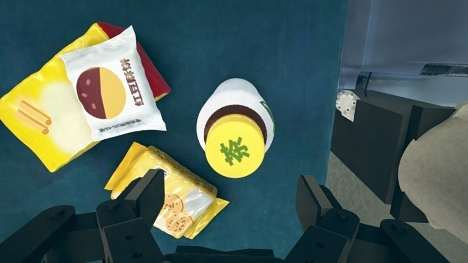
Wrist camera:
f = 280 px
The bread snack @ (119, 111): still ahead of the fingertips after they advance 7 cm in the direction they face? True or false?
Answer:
true
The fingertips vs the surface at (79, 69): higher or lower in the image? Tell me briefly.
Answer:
In the image, the fingertips appear lower than the surface at (79, 69).
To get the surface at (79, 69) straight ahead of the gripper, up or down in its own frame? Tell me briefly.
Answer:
It's up in the gripper's frame.
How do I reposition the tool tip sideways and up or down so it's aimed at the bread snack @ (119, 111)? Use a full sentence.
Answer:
Pointing the fingers straight at the bread snack @ (119, 111) calls for a shift of 12 cm to the left and 2 cm up.
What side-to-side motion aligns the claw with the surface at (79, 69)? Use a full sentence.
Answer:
Measured sideways from the fingers, the position of the surface at (79, 69) is 15 cm to the left.
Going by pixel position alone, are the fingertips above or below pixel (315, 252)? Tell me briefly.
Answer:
The fingertips appear above pixel (315, 252) in the image.
